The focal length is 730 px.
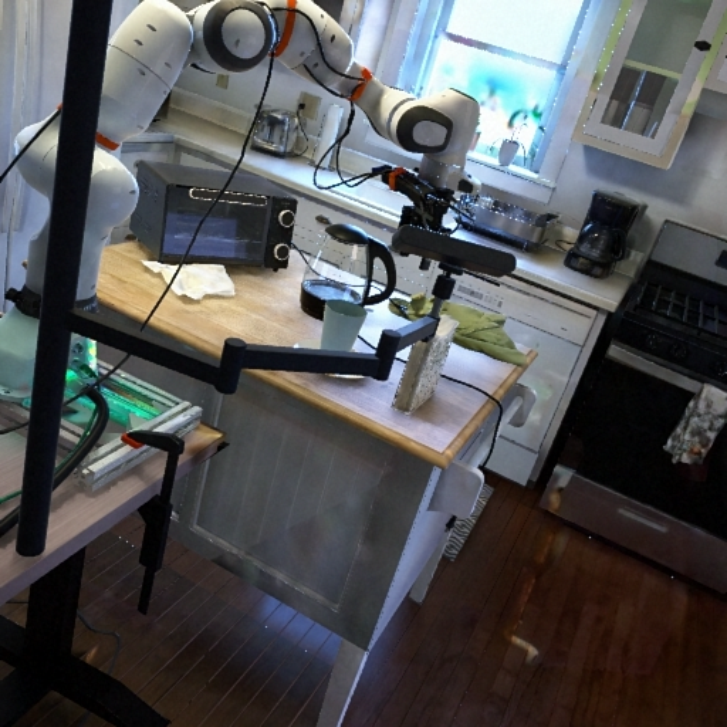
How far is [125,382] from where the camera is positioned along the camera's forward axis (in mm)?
1297

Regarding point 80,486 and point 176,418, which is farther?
point 176,418

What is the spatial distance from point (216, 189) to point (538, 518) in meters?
1.920

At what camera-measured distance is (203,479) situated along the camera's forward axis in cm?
160.8

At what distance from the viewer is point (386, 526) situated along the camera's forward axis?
56.63 inches

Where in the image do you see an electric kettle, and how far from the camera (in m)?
[334,260], 1.690 m

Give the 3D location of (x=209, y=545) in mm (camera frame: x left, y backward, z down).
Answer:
(348, -1648, 412)

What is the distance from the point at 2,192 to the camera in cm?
243.3

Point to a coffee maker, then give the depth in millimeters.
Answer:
(625, 210), 2916 millimeters

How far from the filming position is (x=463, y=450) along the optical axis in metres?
1.666

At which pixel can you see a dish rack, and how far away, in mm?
[504,220], 3036 mm

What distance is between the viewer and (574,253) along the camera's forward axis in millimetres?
3010

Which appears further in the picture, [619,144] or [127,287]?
[619,144]

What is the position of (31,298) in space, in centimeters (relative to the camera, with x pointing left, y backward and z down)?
(53.0, -116.6, -10.3)

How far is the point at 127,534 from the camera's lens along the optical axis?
2.238 metres

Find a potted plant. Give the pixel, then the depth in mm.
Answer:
(510, 151), 3300 mm

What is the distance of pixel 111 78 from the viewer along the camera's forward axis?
1088 mm

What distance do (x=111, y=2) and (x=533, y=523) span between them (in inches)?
103.00

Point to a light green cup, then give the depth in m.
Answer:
(342, 327), 1.460 m

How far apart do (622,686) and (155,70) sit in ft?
6.992

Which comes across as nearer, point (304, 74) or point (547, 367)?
point (304, 74)

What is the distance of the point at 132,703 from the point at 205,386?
70.9cm
